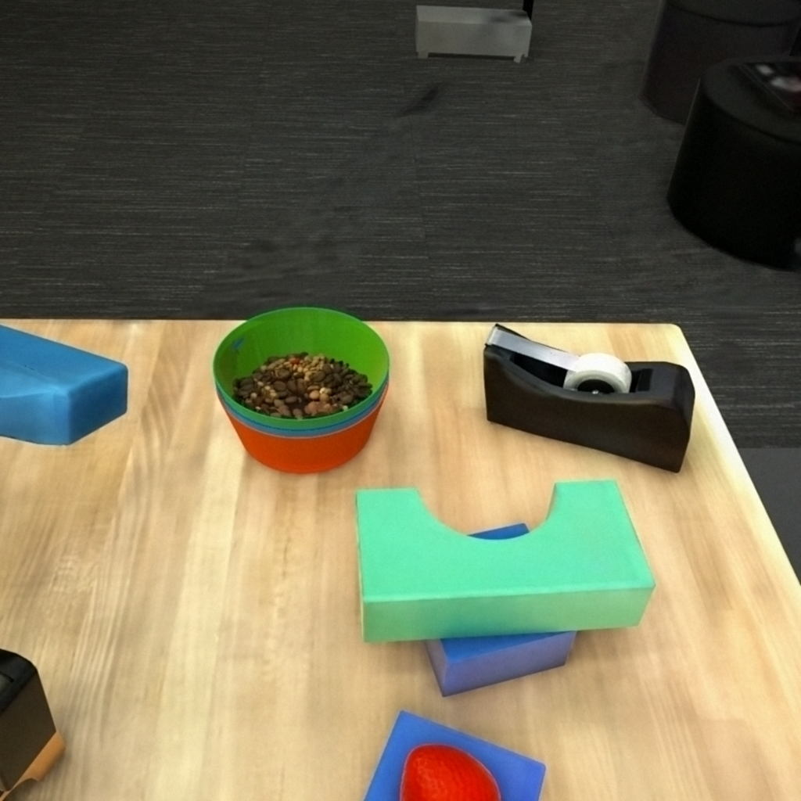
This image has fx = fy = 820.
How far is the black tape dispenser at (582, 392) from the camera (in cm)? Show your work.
Actual size ≈ 14.4 cm
Edges: (483, 366), (691, 422)
Apparent size = √((691 - 483)² + (422 - 366)²) = 215 px
Depth = focal length × actual size / apparent size = 820 × 14.4 / 215 = 54.9 cm
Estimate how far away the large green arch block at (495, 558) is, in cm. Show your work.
Actual size ≈ 15.2 cm
Edges: (358, 566), (642, 550)
Apparent size = √((642 - 358)² + (566 - 550)²) = 284 px
Depth = focal length × actual size / apparent size = 820 × 15.2 / 284 = 43.9 cm
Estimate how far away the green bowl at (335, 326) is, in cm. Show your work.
Actual size ≈ 12.0 cm
Edges: (212, 368), (388, 368)
Apparent size = 388 - 212 = 176 px
Depth = focal length × actual size / apparent size = 820 × 12.0 / 176 = 55.9 cm
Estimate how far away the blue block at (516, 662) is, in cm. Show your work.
Actual size ≈ 7.7 cm
Edges: (432, 668), (566, 660)
Apparent size = √((566 - 432)² + (668 - 660)²) = 134 px
Depth = focal length × actual size / apparent size = 820 × 7.7 / 134 = 47.1 cm
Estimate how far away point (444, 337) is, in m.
0.689
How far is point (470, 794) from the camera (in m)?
0.350
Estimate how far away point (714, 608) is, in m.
0.505
